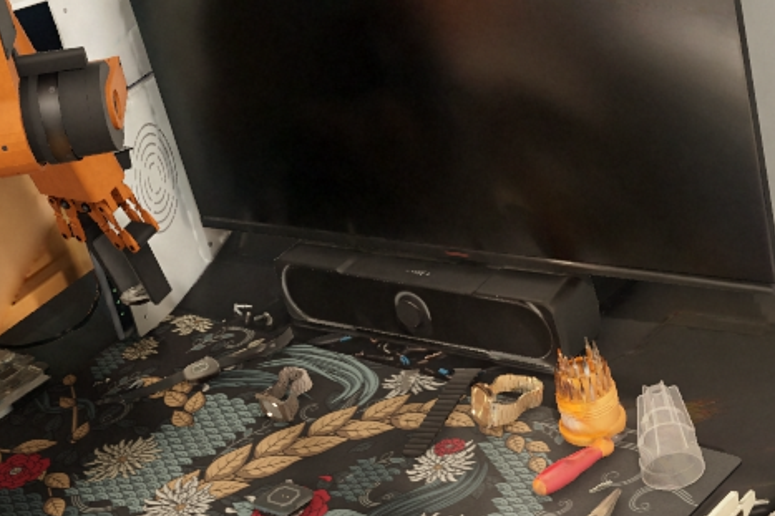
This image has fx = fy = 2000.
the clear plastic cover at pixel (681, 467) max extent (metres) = 0.08
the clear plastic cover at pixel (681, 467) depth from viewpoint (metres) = 1.56
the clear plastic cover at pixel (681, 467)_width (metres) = 0.05
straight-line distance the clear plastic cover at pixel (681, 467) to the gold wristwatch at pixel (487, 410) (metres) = 0.20
